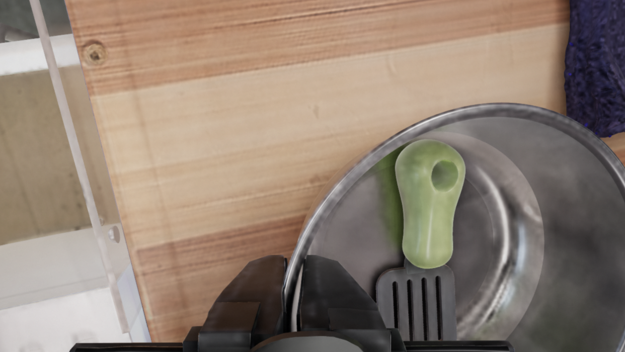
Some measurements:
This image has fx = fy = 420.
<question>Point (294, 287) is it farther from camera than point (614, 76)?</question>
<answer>No.</answer>
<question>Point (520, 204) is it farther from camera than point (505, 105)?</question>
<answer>Yes.</answer>
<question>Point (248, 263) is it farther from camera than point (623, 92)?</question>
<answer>No.</answer>
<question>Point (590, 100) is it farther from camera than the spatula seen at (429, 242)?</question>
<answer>Yes.</answer>
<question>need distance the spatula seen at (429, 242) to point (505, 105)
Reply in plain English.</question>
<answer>The vector from the spatula seen at (429, 242) to point (505, 105) has a length of 2.2 inches.</answer>
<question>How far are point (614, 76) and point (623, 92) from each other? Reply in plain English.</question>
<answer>The estimated distance from point (623, 92) to point (614, 76) is 0.3 inches.</answer>
